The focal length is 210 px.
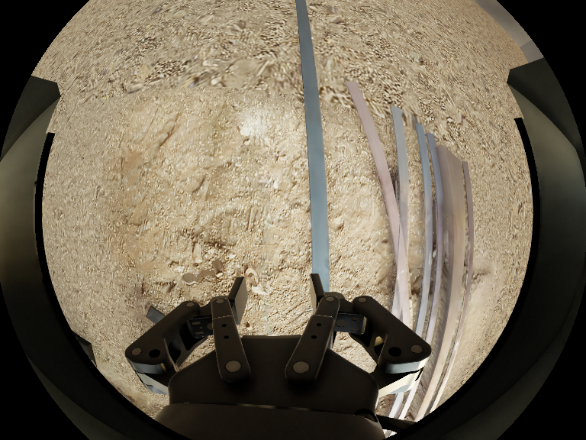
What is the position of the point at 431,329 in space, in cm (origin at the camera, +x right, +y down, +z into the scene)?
(34.8, 27.5, 38.5)

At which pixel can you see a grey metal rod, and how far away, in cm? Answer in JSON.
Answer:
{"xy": [307, 43], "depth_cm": 36.7}

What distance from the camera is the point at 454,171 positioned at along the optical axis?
0.371m

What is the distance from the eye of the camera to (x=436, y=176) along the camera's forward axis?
0.397 metres

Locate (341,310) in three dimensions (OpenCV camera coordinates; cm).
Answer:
(2.8, 5.2, 11.0)

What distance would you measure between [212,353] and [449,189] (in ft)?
1.691

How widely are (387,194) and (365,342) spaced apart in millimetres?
342

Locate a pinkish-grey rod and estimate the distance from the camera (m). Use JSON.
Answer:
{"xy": [387, 188], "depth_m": 0.382}

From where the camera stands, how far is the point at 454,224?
0.371 metres

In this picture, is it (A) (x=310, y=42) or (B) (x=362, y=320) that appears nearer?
(B) (x=362, y=320)

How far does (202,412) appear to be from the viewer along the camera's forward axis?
0.027 metres

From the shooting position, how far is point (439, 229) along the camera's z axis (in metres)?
0.393

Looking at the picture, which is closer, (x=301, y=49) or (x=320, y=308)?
(x=320, y=308)

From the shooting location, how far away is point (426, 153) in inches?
15.72

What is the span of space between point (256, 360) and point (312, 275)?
89mm

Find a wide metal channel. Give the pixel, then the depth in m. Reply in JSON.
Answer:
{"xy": [455, 198], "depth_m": 0.371}

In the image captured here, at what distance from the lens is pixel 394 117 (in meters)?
0.383

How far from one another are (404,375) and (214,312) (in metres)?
0.100

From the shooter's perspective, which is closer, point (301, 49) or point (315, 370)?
point (315, 370)

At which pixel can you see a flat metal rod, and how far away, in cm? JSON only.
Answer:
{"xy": [403, 241], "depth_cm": 38.0}

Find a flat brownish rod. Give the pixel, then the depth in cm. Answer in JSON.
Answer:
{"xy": [445, 380], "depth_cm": 41.1}

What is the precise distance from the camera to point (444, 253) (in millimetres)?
403
